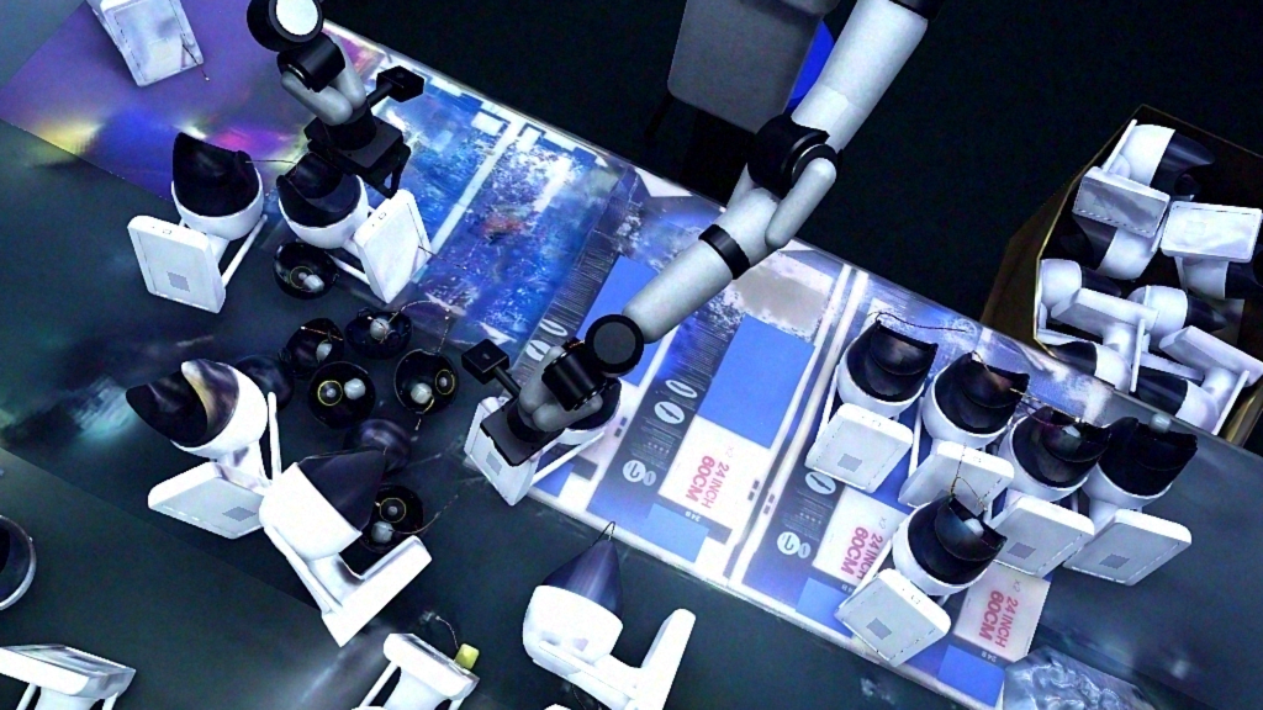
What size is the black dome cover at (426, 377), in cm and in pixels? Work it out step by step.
True size ≈ 8.9 cm
Edge pixels: (426, 349), (426, 415)
Apparent size = 415 - 349 = 66 px
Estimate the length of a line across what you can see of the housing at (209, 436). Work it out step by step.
True size ≈ 23.3 cm
Edge pixels: (193, 359), (230, 538)
Apparent size = sqrt((230 - 193)^2 + (538 - 359)^2) = 183 px
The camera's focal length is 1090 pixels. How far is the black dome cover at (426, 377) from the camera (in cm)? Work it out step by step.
Depth = focal length * true size / apparent size = 1090 * 8.9 / 66 = 147.0 cm
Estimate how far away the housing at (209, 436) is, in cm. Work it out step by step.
Depth = focal length * true size / apparent size = 1090 * 23.3 / 183 = 138.8 cm
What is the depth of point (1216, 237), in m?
1.899
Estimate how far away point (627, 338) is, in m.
1.159
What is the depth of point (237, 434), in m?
1.323
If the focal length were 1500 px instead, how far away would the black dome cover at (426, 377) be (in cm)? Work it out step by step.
Depth = focal length * true size / apparent size = 1500 * 8.9 / 66 = 202.3 cm
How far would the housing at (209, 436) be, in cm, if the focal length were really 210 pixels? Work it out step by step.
Depth = focal length * true size / apparent size = 210 * 23.3 / 183 = 26.7 cm
